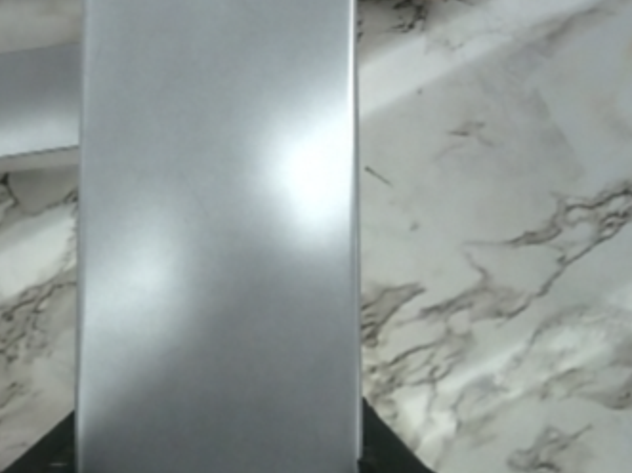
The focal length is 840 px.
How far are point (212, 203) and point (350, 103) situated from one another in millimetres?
22

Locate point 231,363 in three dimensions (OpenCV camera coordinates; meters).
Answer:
(-0.011, 0.017, 0.109)

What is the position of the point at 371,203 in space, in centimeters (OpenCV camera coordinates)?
(2.2, -1.4, 34.6)

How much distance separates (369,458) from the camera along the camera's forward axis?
0.109 m

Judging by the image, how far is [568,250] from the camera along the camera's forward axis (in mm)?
353

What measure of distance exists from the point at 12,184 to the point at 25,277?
0.127 ft

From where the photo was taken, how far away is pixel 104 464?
0.353 feet

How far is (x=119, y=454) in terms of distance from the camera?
10.8 cm

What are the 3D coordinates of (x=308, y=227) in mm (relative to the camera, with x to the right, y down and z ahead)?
(-1, -1, 110)

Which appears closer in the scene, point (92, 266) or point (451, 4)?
point (92, 266)

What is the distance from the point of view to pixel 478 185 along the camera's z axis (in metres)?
0.350

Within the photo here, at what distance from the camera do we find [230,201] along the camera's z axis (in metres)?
0.110

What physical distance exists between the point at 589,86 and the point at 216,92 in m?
0.277

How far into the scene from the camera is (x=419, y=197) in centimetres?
34.8

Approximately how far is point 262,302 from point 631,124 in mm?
286

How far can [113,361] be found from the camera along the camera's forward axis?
0.356 feet

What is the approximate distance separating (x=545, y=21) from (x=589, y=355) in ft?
0.452

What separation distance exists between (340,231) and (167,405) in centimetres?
3.2

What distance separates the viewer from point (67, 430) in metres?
0.121

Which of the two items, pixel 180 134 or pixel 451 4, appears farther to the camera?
pixel 451 4
